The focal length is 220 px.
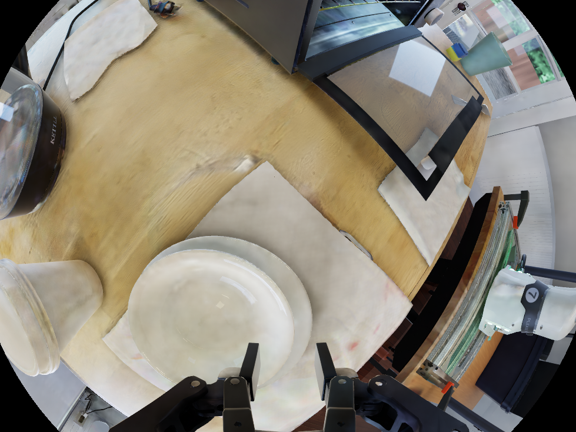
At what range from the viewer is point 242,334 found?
0.18 m

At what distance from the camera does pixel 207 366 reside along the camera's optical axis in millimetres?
159

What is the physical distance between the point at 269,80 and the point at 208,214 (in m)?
0.15

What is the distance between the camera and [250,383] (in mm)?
87

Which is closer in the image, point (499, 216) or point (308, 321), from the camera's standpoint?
point (308, 321)

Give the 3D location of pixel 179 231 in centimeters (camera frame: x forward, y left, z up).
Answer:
(17.9, 9.9, -1.4)

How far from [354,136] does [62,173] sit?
33.7cm

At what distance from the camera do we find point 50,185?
0.13m

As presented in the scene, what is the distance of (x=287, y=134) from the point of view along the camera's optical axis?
8.02 inches

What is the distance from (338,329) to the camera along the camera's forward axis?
215mm

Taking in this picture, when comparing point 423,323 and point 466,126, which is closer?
point 466,126

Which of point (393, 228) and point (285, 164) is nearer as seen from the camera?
point (285, 164)

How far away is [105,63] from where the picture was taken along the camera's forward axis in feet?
0.47

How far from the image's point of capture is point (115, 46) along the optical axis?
0.14 m

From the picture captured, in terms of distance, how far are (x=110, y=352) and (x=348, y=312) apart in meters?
0.28

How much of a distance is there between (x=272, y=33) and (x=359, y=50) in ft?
0.35

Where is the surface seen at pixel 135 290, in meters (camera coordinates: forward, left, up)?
(0.127, 0.115, -0.056)
